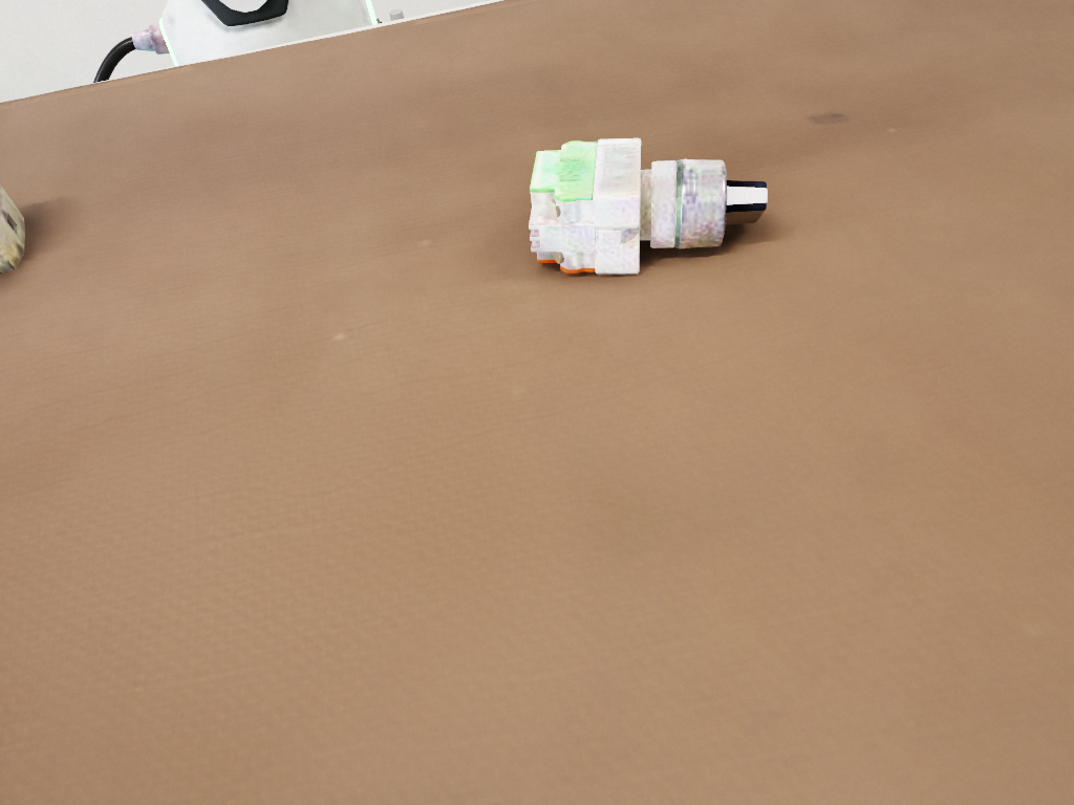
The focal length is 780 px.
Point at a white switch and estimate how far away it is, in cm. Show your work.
Position in the image: (606, 207)
Endpoints: (532, 206), (766, 206)
Apparent span = 766 − 532 = 234 px
True span ≈ 7.4 cm
Distance from the camera = focal length × true span / apparent span = 780 × 7.4 / 234 = 24.7 cm
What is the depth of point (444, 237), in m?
0.289
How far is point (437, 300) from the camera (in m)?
0.263
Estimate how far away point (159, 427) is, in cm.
23.8
